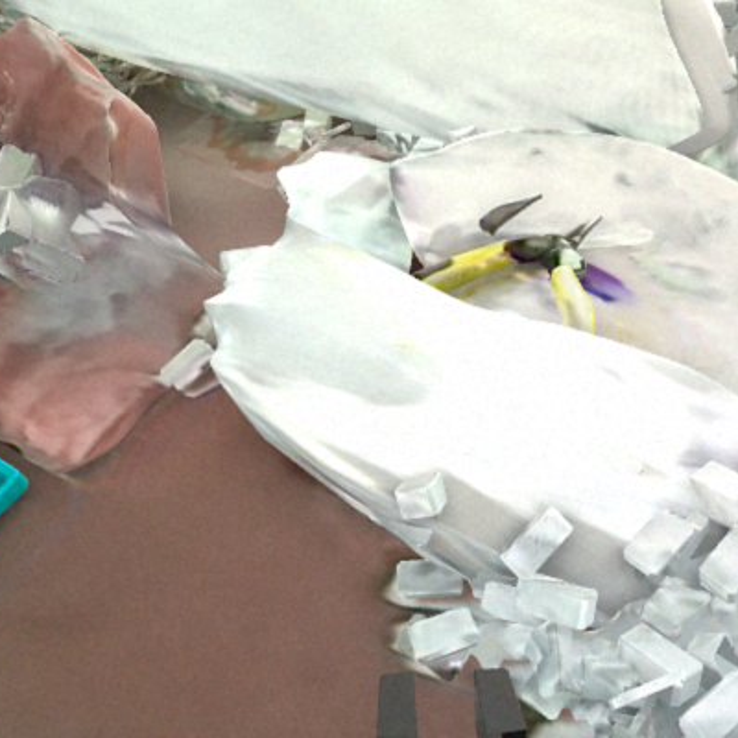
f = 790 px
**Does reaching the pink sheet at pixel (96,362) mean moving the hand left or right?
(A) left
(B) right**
(A) left

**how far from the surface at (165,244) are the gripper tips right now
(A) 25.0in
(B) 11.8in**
(B) 11.8in

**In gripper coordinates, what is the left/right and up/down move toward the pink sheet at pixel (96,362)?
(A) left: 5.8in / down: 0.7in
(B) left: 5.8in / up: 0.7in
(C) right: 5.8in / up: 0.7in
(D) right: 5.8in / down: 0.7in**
(B) left: 5.8in / up: 0.7in

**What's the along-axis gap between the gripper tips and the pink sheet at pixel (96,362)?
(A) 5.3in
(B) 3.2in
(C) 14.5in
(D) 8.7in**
(D) 8.7in

